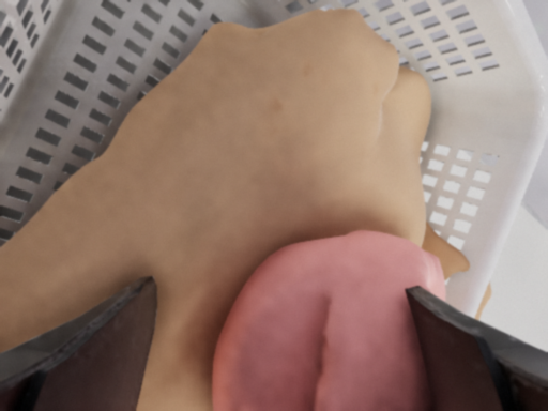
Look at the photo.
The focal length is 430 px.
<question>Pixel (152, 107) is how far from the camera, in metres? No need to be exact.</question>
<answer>Looks like 0.17m.</answer>
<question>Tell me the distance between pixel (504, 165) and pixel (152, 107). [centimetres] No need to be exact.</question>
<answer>Straight line: 19cm.</answer>
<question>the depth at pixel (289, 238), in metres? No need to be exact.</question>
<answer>0.16m.</answer>
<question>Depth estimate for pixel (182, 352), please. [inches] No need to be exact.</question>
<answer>6in or so.</answer>
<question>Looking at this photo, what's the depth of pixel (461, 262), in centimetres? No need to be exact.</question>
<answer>It's 24cm away.</answer>
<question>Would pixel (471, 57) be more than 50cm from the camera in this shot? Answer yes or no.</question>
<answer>No.</answer>
